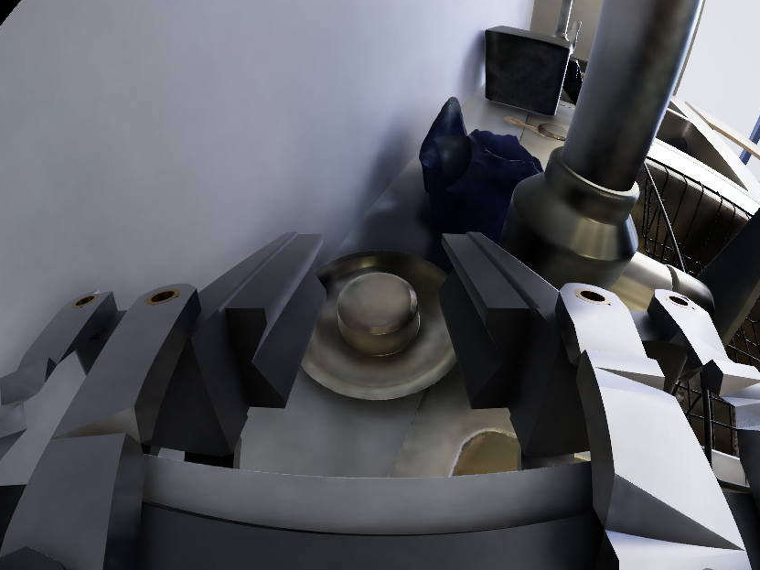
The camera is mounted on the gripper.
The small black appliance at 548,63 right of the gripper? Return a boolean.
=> true
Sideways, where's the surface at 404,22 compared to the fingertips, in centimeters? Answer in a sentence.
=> The lateral offset of the surface at 404,22 from the gripper fingertips is 1.1 cm to the right.
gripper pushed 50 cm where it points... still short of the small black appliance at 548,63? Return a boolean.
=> false
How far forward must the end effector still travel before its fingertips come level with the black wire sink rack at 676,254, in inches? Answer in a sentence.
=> Moving straight along its axis, the tool tip reaches the level of the black wire sink rack at 676,254 after 3.5 in.
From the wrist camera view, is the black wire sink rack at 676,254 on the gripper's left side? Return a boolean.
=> false
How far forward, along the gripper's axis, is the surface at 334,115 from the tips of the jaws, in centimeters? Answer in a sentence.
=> The forward distance from the fingertips along the gripper's pointing direction to the surface at 334,115 is 6.2 cm.
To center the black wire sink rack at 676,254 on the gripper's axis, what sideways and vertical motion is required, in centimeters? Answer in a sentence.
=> The alignment correction needed for the black wire sink rack at 676,254 in gripper coordinates is 21.4 cm to the right and 1.2 cm down.
